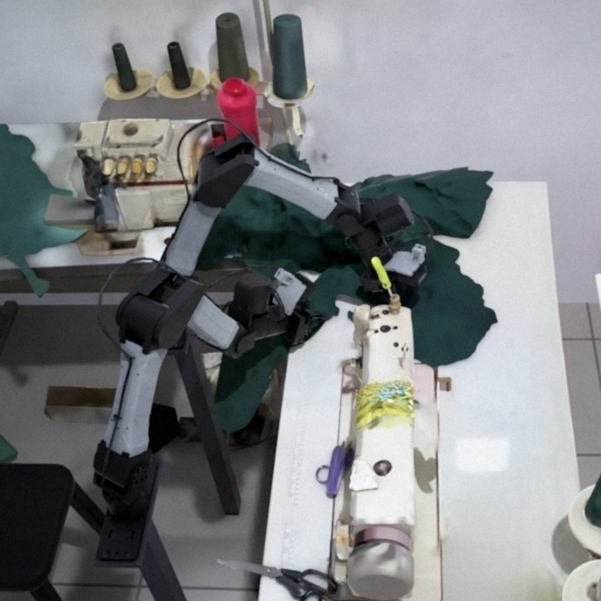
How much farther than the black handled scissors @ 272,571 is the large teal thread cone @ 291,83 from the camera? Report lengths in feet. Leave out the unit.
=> 2.0
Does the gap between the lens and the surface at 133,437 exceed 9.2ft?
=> No.
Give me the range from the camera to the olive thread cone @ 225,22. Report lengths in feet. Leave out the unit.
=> 6.9
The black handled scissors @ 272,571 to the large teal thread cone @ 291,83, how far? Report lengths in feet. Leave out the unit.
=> 3.7
